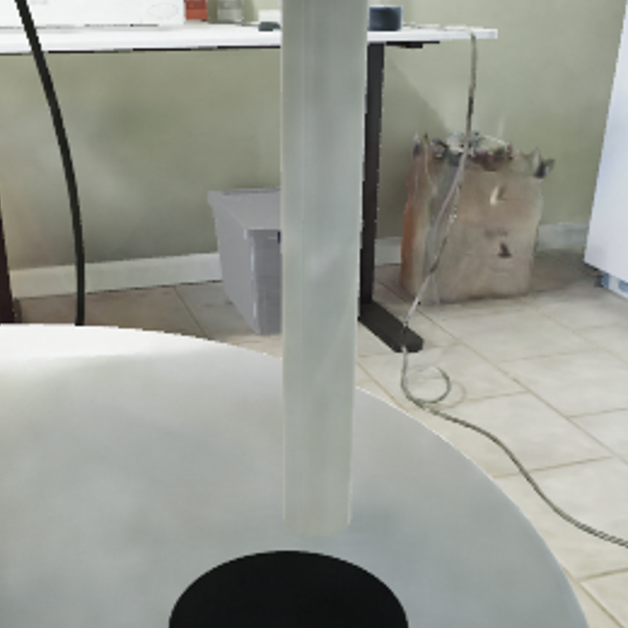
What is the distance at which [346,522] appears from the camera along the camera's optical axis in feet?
1.121

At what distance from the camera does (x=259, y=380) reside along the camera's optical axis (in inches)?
18.78

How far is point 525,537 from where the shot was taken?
1.111ft

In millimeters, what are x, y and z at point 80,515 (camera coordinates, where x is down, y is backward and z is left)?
(85, -347, 97)

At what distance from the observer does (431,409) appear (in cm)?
181.2

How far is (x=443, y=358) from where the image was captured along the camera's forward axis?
2097 mm

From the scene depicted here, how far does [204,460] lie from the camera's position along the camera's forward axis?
0.392 m

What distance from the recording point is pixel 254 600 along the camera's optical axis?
0.160 m

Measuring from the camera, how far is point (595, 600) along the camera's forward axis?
4.090 feet

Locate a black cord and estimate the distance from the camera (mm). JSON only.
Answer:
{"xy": [30, 37], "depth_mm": 593}
